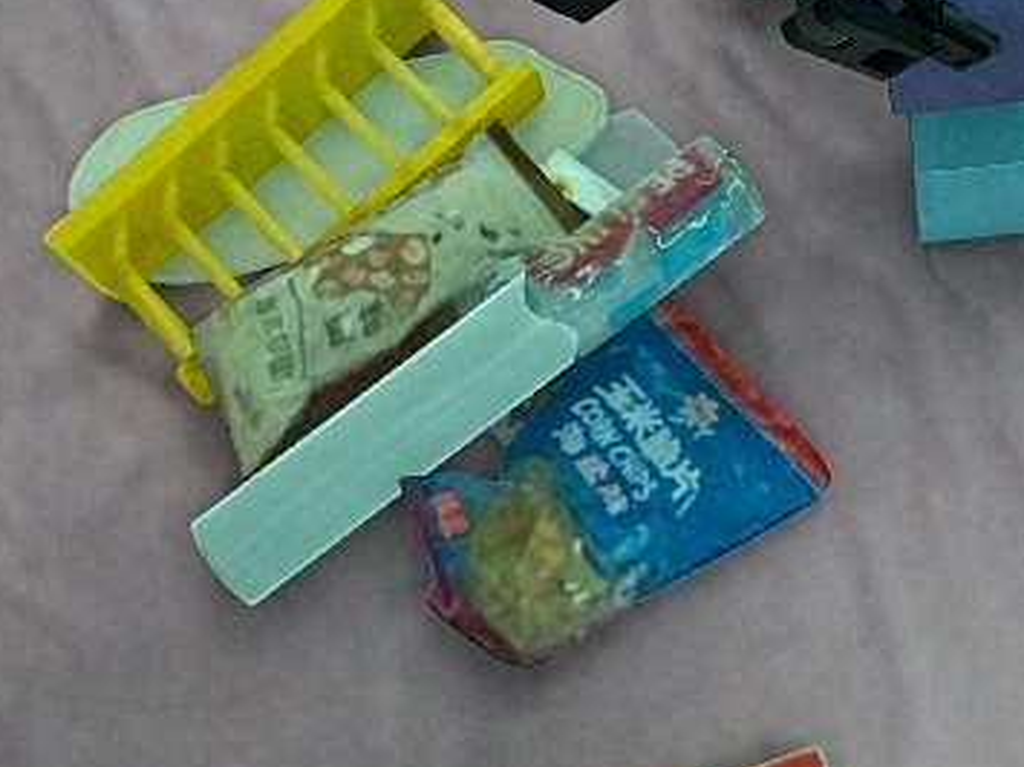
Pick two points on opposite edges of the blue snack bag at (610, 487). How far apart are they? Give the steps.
Actual size: about 17.5 cm
Endpoints: (432, 610), (755, 387)
Apparent size = sqrt((755 - 432)^2 + (610 - 387)^2) = 393 px
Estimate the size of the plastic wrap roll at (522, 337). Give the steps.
Actual size: about 28.8 cm
Endpoints: (216, 571), (741, 170)
Apparent size = sqrt((741 - 216)^2 + (571 - 170)^2) = 661 px
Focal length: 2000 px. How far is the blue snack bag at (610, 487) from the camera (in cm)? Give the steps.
Depth = focal length * actual size / apparent size = 2000 * 17.5 / 393 = 89.1 cm
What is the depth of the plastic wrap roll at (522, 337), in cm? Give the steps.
Depth = focal length * actual size / apparent size = 2000 * 28.8 / 661 = 87.1 cm
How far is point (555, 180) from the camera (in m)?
0.959
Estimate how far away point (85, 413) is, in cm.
96.1
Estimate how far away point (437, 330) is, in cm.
91.7
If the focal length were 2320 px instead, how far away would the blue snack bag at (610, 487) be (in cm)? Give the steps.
Depth = focal length * actual size / apparent size = 2320 * 17.5 / 393 = 103.3 cm
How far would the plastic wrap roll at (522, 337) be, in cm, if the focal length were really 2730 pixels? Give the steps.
Depth = focal length * actual size / apparent size = 2730 * 28.8 / 661 = 118.9 cm
